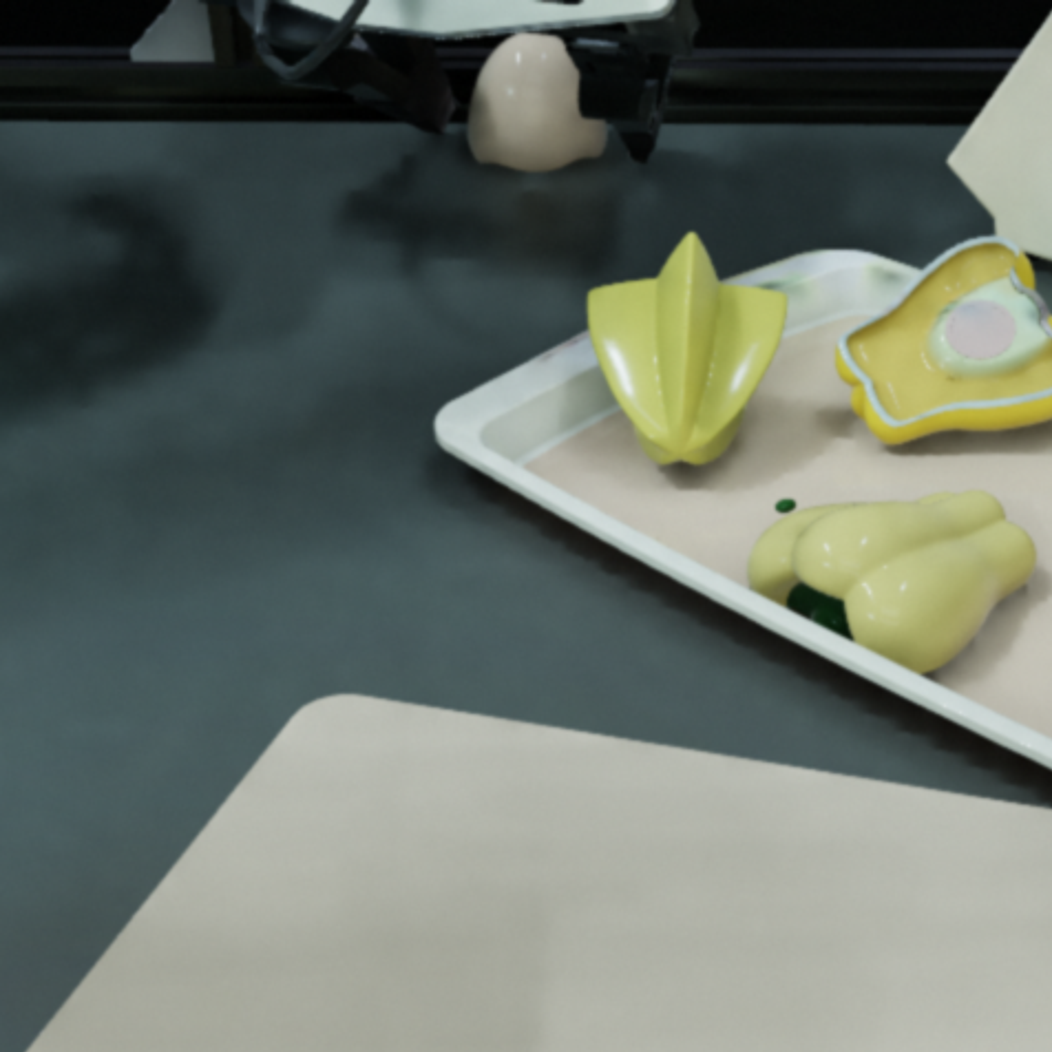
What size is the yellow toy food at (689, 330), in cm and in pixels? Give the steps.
Real size ≈ 4.1 cm
Endpoints: (658, 276), (742, 420)
Size in pixels = √((742 − 658)² + (420 − 276)²) = 167 px
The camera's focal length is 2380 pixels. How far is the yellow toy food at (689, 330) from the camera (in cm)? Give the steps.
Depth = focal length × real size / size in pixels = 2380 × 4.1 / 167 = 58.4 cm
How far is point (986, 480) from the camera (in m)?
0.554
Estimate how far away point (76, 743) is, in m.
0.475
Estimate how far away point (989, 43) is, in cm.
77.8
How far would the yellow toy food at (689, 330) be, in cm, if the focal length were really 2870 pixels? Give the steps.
Depth = focal length × real size / size in pixels = 2870 × 4.1 / 167 = 70.5 cm
